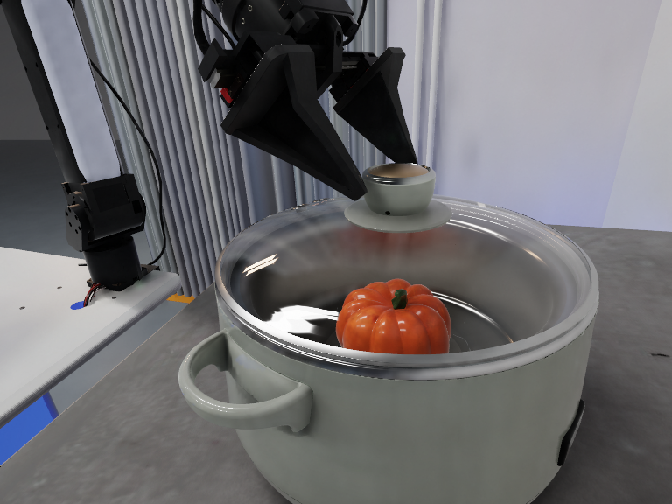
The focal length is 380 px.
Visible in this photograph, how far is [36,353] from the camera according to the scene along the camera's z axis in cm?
39.2

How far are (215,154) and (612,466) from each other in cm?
152.5

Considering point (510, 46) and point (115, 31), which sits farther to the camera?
point (115, 31)

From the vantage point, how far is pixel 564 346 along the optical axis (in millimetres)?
171

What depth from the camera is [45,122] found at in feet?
1.406

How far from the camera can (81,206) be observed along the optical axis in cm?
44.5

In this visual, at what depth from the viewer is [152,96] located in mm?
1505

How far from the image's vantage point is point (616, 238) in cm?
58.8

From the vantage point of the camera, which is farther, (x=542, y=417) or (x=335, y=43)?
(x=335, y=43)

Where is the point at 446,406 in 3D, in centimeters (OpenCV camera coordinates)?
(4.7, 6.5, 16.1)

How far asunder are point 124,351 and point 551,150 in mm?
1755

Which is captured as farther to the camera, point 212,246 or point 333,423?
point 212,246

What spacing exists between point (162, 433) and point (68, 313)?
251 millimetres

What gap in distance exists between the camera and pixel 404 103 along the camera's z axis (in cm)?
126.3

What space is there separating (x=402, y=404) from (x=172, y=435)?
8.58 inches

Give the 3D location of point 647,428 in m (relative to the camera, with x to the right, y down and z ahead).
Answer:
(0.229, 0.130, 0.283)

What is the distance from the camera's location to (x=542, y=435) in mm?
185
